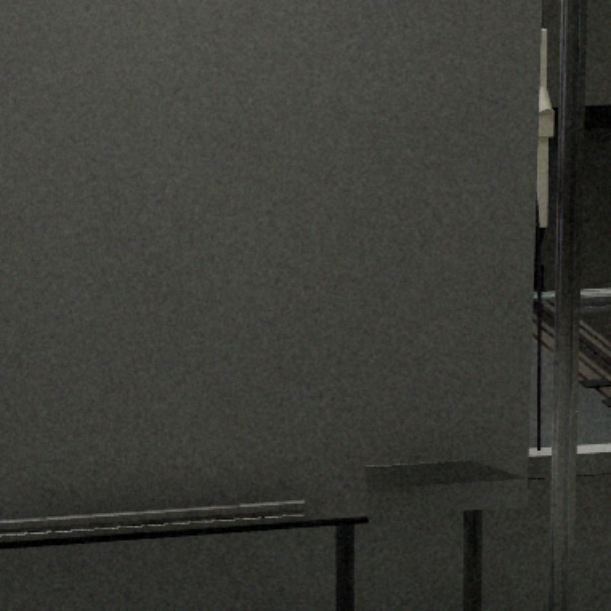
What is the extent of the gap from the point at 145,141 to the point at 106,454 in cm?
45.7

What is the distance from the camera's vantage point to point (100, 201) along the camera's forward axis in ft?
13.161

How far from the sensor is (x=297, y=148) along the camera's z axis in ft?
13.256

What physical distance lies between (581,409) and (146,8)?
101.3cm

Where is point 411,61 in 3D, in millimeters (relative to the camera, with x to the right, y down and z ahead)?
(147, -339, 4033)

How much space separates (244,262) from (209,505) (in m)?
0.365

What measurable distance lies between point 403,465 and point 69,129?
2.311 feet

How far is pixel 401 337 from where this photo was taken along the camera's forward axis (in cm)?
415.0

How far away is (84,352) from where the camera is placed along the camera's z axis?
4067 millimetres

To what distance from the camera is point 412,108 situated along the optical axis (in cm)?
405.3

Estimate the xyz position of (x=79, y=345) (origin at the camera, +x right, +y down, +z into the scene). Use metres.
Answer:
(-0.317, 0.056, 4.063)

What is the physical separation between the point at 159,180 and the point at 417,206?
1.217 feet

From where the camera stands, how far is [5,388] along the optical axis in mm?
4062

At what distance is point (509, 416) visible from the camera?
4.215 metres

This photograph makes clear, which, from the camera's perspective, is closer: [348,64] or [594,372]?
[348,64]

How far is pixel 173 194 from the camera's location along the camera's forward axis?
4028mm

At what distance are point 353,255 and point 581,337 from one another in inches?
37.87

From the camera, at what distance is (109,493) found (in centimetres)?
413.1

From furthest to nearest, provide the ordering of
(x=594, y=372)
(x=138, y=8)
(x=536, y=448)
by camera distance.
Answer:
(x=594, y=372) → (x=536, y=448) → (x=138, y=8)

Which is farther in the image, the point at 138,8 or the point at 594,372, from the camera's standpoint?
the point at 594,372

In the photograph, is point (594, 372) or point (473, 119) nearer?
point (473, 119)

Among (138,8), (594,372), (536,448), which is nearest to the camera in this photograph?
(138,8)

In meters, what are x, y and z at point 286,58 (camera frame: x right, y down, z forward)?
(-0.027, -0.341, 4.001)
